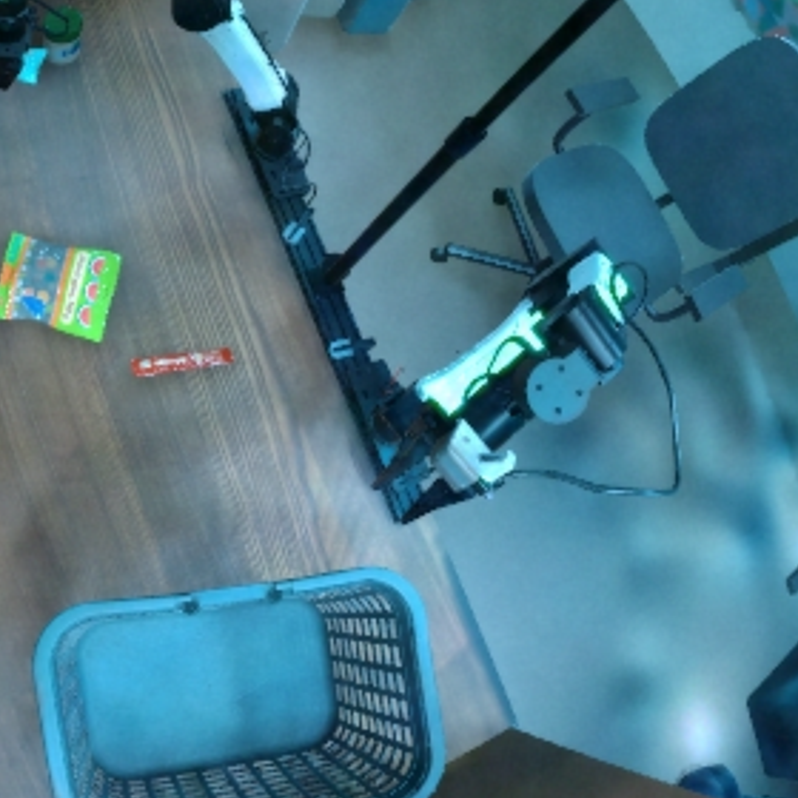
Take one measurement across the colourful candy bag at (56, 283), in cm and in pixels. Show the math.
Actual size ≈ 11.5 cm
Edge pixels: (47, 324), (65, 248)
Size in pixels = √((65 − 47)² + (324 − 248)²) = 78 px
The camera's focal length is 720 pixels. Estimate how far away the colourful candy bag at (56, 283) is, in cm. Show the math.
Distance from the camera = focal length × actual size / size in pixels = 720 × 11.5 / 78 = 106.2 cm
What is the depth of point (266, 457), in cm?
107.7
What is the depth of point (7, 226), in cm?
102.7
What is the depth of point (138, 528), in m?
0.987
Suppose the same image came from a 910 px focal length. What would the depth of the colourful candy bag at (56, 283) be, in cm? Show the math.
Distance from the camera = focal length × actual size / size in pixels = 910 × 11.5 / 78 = 134.2 cm
